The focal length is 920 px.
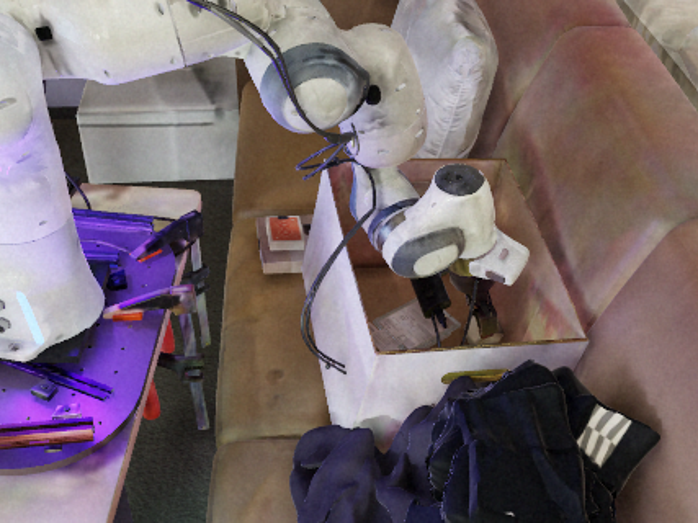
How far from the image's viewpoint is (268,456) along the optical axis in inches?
55.12

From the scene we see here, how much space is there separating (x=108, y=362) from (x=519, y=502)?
19.89 inches

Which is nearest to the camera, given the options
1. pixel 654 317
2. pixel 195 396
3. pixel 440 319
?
pixel 654 317

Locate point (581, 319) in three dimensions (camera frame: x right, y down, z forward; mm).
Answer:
(340, 85, 1348)

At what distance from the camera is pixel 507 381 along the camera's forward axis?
113.1 cm

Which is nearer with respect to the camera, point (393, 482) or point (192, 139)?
point (393, 482)

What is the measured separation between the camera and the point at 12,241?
3.298ft

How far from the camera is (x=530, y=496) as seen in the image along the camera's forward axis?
3.353 feet

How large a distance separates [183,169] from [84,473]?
183.7 centimetres

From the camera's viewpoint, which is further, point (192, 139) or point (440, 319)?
point (192, 139)

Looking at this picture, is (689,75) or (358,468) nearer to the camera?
(358,468)

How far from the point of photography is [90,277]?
1.119 meters

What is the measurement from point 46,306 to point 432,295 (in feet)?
1.875

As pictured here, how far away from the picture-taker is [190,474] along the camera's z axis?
75.71 inches

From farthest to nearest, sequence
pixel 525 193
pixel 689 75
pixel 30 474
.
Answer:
pixel 689 75, pixel 525 193, pixel 30 474

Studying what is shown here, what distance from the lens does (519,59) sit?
1806mm

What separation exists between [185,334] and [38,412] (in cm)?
22.9

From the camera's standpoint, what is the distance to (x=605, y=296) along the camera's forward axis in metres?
1.309

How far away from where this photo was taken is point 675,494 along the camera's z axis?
104.7 cm

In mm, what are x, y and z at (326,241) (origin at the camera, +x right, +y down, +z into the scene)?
(-36, -32, 1445)

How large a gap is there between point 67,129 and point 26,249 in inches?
82.14

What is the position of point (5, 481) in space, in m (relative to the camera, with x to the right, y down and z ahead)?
(-0.364, 0.233, 0.974)

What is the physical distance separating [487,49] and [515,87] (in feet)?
0.336
